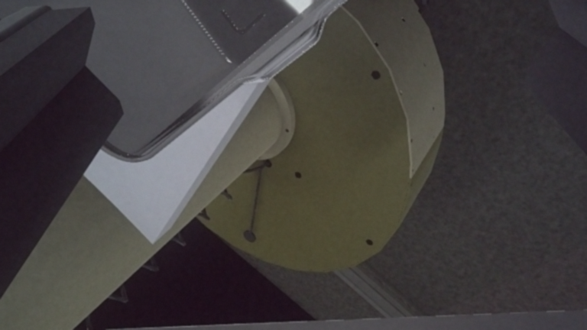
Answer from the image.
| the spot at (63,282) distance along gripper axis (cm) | 21.6 |
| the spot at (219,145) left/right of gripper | left |
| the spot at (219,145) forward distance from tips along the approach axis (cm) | 18.7 |
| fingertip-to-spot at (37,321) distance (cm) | 44.8 |
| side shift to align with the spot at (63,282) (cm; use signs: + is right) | -22.6 |
